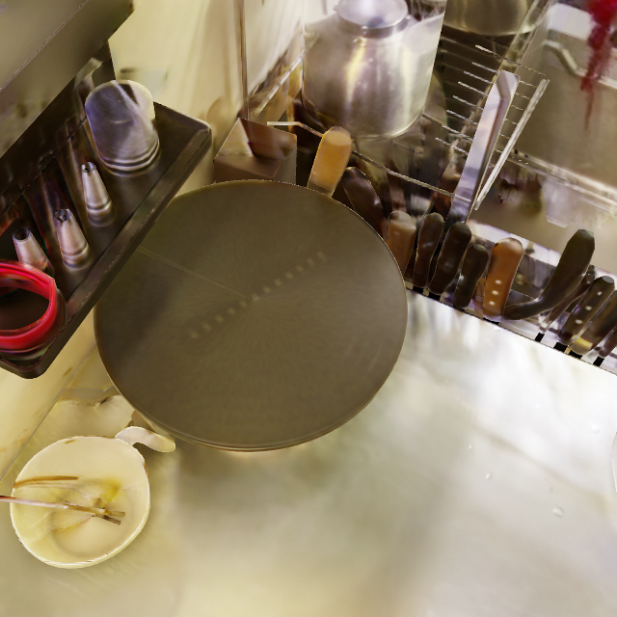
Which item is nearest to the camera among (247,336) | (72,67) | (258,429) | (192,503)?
(72,67)

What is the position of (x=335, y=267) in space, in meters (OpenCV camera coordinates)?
(0.027, -0.040, 0.815)

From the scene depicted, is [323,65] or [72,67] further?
[323,65]

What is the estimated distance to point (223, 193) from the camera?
2.819 feet

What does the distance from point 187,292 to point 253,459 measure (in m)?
0.187

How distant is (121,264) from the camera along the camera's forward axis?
601 millimetres

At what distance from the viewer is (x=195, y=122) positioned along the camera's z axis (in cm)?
66.6

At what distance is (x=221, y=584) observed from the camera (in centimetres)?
78.1

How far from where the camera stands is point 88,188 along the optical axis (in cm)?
58.7

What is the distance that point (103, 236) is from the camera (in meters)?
0.615

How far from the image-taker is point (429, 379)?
35.46 inches

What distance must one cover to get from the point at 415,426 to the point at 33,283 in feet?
1.465

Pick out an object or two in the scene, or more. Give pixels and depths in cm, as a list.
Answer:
- long black knife [574,259]: 81.5 cm
- cake turntable [263,368]: 75.5 cm
- dark brown knife [460,232]: 86.1 cm
- small silver cup [136,133]: 60.6 cm
- cream jug [73,468]: 80.0 cm
- thin sticks [6,499]: 73.0 cm

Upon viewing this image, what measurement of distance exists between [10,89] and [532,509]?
0.639 metres

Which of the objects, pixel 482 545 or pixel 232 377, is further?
pixel 482 545

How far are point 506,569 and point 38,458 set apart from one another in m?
0.455

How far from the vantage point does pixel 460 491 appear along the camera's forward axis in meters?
0.836

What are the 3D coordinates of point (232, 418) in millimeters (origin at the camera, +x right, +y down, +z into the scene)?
(-66, 97, 728)
